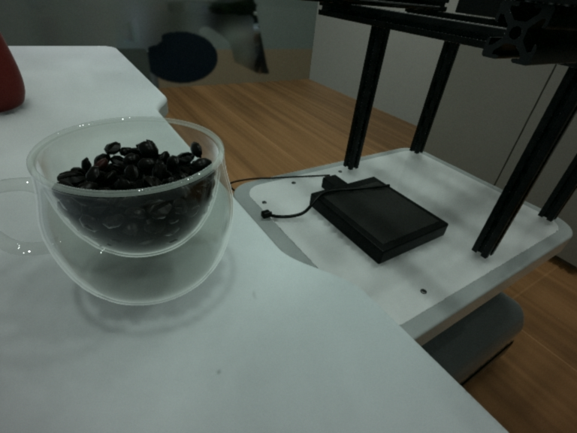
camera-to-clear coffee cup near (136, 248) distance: 14.3 centimeters.
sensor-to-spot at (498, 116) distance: 149.4 centimeters.
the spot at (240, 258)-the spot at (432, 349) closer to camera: The spot at (240, 258).
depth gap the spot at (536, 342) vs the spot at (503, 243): 41.3 centimeters.
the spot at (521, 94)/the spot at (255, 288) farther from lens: The spot at (521, 94).
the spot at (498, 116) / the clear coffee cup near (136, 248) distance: 174.7 centimeters.
